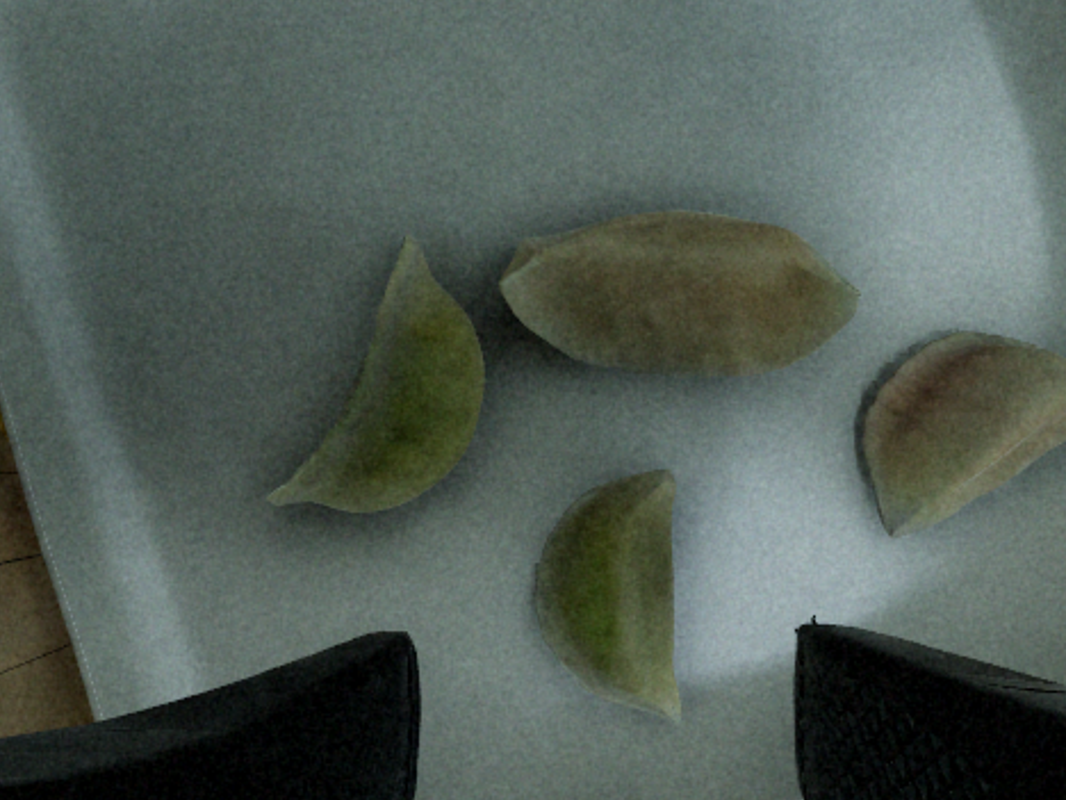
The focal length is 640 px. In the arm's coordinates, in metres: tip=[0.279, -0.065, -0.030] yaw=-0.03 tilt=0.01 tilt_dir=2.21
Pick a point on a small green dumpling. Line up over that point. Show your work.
Small green dumpling: at (607, 600)
Spot straight below the gripper: (595, 621)
Error right in the picture ≈ 0.002 m
Error up in the picture ≈ 0.004 m
Picture right, in the arm's axes = (cos(yaw), sin(yaw)) = (cos(-0.03), sin(-0.03)) = (1.000, -0.030)
Picture up, in the arm's axes = (-sin(yaw), cos(yaw)) = (0.030, 1.000)
Move = error right · picture right + error up · picture up = 0.002 · (1.000, -0.030) + 0.004 · (0.030, 1.000) = (0.002, 0.004) m
Goal = tip + move = (0.279, -0.065) + (0.002, 0.004) = (0.281, -0.061) m
Distance to move = √(0.002² + 0.004²) = 0.004 m
Already lined up (within 0.02 m)? 0.004 < 0.02, so yes
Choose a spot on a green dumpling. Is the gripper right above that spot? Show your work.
Green dumpling: at (417, 354)
Spot straight below the gripper: (595, 621)
Error right in the picture ≈ -0.031 m
Error up in the picture ≈ 0.049 m
Picture right, in the arm's axes = (cos(yaw), sin(yaw)) = (cos(-0.03), sin(-0.03)) = (1.000, -0.030)
Picture up, in the arm's axes = (-sin(yaw), cos(yaw)) = (0.030, 1.000)
Move = error right · picture right + error up · picture up = -0.031 · (1.000, -0.030) + 0.049 · (0.030, 1.000) = (-0.030, 0.050) m
Goal = tip + move = (0.279, -0.065) + (-0.030, 0.050) = (0.249, -0.015) m
Distance to move = √((-0.030)² + 0.050²) = 0.058 m
Lined up (within 0.02 m)? 0.058 ≥ 0.02, so no
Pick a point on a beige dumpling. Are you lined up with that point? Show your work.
Beige dumpling: at (935, 463)
Spot straight below the gripper: (595, 621)
Error right in the picture ≈ 0.063 m
Error up in the picture ≈ 0.030 m
Picture right, in the arm's axes = (cos(yaw), sin(yaw)) = (cos(-0.03), sin(-0.03)) = (1.000, -0.030)
Picture up, in the arm's axes = (-sin(yaw), cos(yaw)) = (0.030, 1.000)
Move = error right · picture right + error up · picture up = 0.063 · (1.000, -0.030) + 0.030 · (0.030, 1.000) = (0.064, 0.028) m
Goal = tip + move = (0.279, -0.065) + (0.064, 0.028) = (0.343, -0.037) m
Distance to move = √(0.064² + 0.028²) = 0.070 m
Lined up (within 0.02 m)? 0.070 ≥ 0.02, so no
